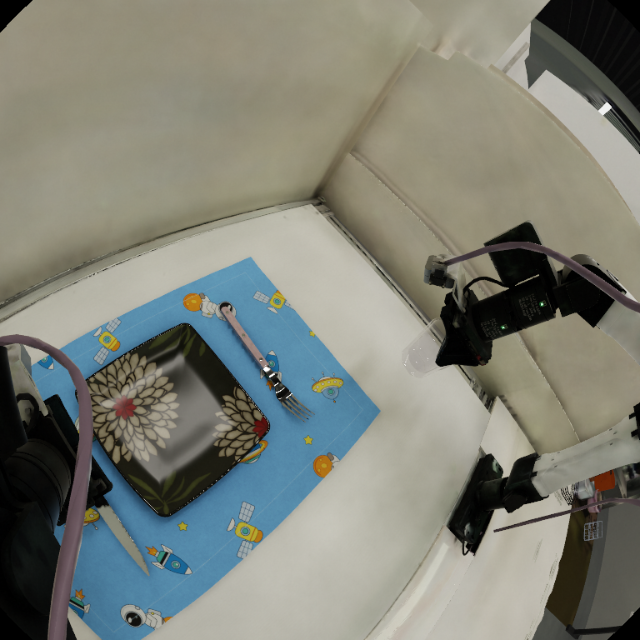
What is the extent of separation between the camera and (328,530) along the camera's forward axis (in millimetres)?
343

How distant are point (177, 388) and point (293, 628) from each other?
1.218ft

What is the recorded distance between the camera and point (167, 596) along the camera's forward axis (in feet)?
0.678

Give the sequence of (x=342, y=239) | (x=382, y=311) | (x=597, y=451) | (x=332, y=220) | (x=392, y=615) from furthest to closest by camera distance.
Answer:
1. (x=332, y=220)
2. (x=342, y=239)
3. (x=382, y=311)
4. (x=392, y=615)
5. (x=597, y=451)

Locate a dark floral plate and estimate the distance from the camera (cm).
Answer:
[186,399], 34.9 cm

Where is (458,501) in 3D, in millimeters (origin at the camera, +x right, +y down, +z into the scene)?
(273, 356, 462)

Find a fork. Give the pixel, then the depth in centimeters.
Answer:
(234,324), 43.9 centimeters

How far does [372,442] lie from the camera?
0.450 metres

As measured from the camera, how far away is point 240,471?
0.339 meters

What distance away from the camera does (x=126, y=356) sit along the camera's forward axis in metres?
0.321

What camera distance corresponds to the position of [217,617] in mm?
215

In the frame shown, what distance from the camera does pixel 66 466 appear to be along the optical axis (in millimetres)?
154

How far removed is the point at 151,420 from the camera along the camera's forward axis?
0.313 metres

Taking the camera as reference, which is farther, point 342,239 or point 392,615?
point 342,239

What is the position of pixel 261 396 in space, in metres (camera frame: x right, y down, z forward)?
(-0.084, 0.109, 0.409)

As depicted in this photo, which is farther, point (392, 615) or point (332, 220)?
point (332, 220)

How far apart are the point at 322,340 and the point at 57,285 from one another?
468 millimetres

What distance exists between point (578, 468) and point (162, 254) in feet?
2.484

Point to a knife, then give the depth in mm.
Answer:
(107, 513), 229 mm

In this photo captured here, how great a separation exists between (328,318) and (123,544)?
19.06 inches
